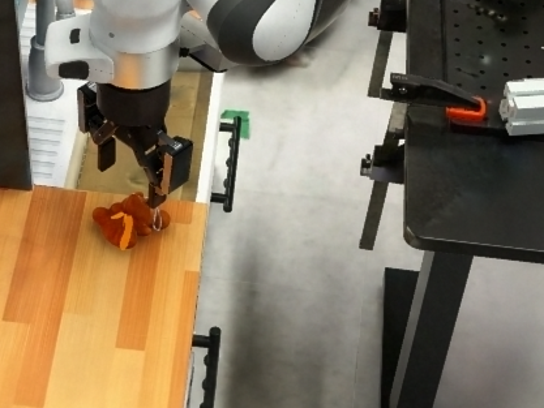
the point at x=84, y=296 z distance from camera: 5 feet
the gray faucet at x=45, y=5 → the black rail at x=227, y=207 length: 2 feet
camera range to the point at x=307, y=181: 9 feet
